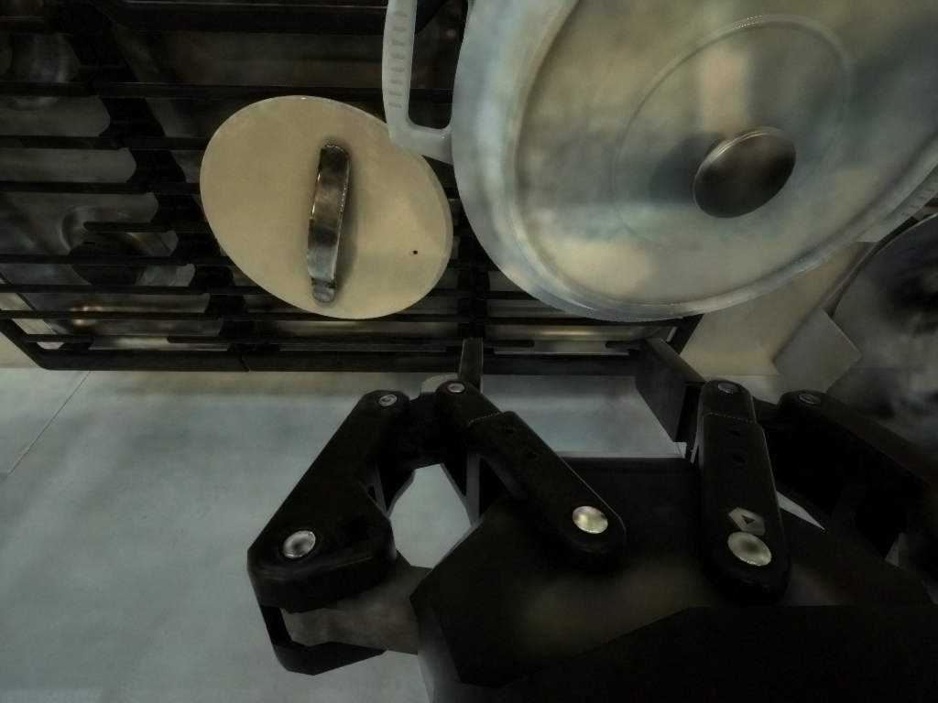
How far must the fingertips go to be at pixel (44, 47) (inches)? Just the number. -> 17.6
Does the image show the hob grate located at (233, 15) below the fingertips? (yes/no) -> no
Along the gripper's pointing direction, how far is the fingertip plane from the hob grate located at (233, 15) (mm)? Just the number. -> 163
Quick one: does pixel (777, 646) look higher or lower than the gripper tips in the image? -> lower
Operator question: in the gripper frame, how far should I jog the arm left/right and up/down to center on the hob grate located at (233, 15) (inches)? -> 7.2 left; 5.9 up
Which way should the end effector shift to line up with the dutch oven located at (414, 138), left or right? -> left
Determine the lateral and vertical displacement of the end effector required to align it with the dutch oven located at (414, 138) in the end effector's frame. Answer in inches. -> 2.6 left; 3.2 up
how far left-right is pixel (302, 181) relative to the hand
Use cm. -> 16.7 left
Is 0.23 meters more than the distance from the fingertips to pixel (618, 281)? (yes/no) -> yes
